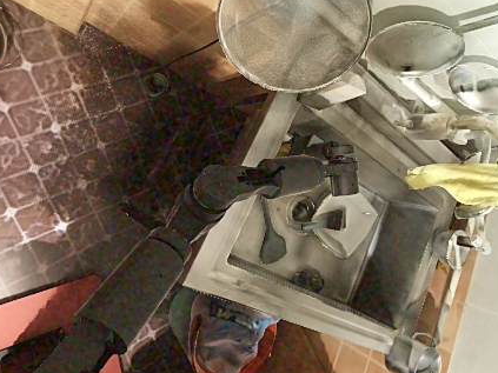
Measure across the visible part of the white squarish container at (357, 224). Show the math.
Real size ≈ 21.2 cm
Edge pixels: (321, 242), (366, 198)
Size in the image = sqrt((366 - 321)^2 + (242 - 198)^2) = 63 px
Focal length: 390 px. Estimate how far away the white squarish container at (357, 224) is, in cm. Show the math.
Distance = focal length * real size / size in the image = 390 * 21.2 / 63 = 131.2 cm
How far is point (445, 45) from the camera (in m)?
0.729
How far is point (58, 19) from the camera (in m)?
1.249
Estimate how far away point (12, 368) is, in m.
1.127
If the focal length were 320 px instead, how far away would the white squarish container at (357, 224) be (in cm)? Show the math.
Distance = focal length * real size / size in the image = 320 * 21.2 / 63 = 107.7 cm
